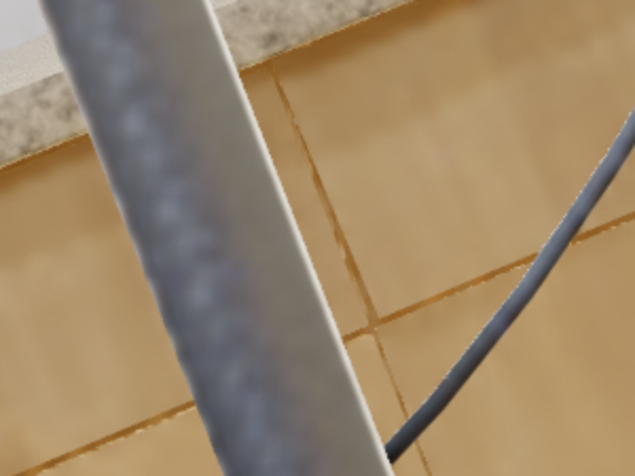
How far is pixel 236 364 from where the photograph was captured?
95.7cm

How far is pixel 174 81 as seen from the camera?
3.121 ft

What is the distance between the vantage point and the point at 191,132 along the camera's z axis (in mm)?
952

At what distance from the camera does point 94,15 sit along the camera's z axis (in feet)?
3.118

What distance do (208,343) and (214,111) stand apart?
0.046 m

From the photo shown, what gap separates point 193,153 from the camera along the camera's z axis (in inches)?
37.50

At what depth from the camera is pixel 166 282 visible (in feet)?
3.149

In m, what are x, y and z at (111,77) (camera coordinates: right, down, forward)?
(-0.040, -0.031, 0.953)

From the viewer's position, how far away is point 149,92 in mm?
951

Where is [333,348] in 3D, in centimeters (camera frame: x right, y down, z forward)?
(0.3, 2.2, 96.4)

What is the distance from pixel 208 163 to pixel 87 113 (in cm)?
2.7

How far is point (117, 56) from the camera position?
3.120 ft

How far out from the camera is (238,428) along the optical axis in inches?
37.83

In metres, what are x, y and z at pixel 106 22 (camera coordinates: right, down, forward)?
(-0.041, -0.042, 0.950)
